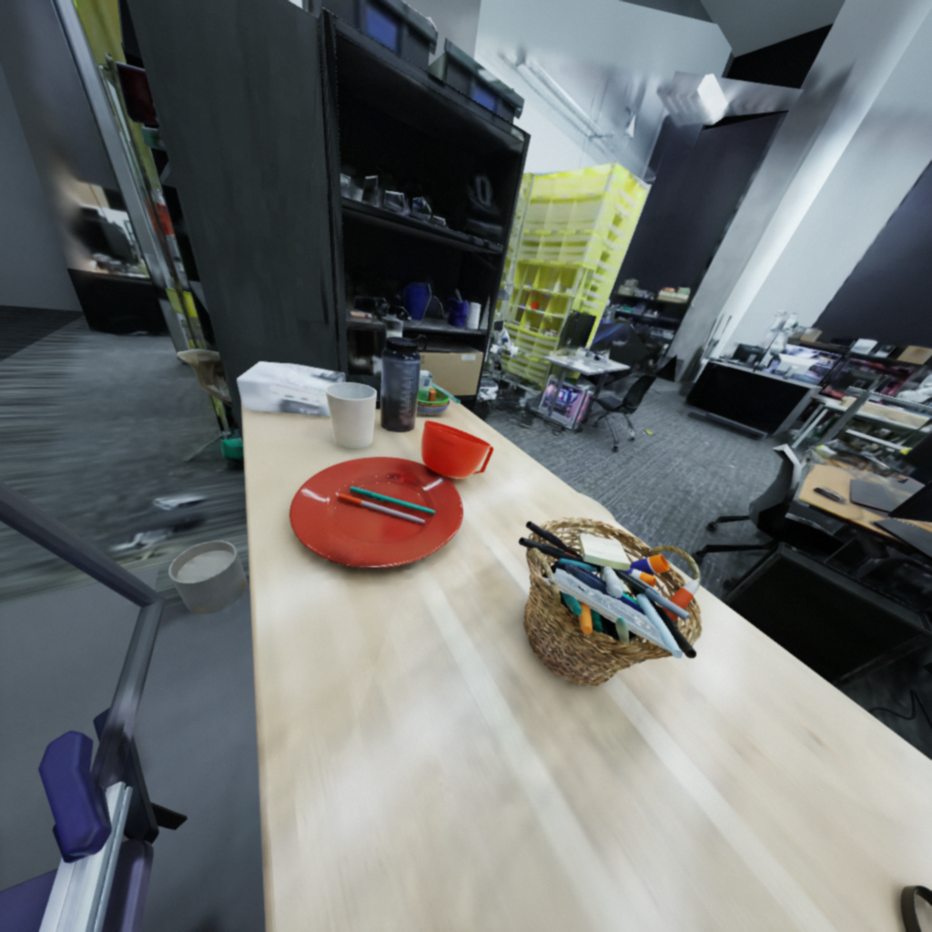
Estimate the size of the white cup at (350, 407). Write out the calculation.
Physical size ≈ 14.8 cm
Opposite edges: (350, 382), (350, 449)
Size in pixels = 449 - 382 = 67 px
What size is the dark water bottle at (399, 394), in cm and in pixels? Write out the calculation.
Physical size ≈ 18.7 cm
Opposite edges: (399, 432), (401, 353)
Size in pixels = √((401 - 399)² + (432 - 353)²) = 79 px
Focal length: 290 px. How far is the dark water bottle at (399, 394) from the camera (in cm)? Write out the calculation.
Depth = focal length · physical size / size in pixels = 290 · 18.7 / 79 = 68.6 cm
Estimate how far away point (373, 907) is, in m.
0.189
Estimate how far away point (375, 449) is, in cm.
65.1
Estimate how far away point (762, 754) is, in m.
0.297
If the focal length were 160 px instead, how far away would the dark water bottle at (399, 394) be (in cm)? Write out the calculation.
Depth = focal length · physical size / size in pixels = 160 · 18.7 / 79 = 37.9 cm
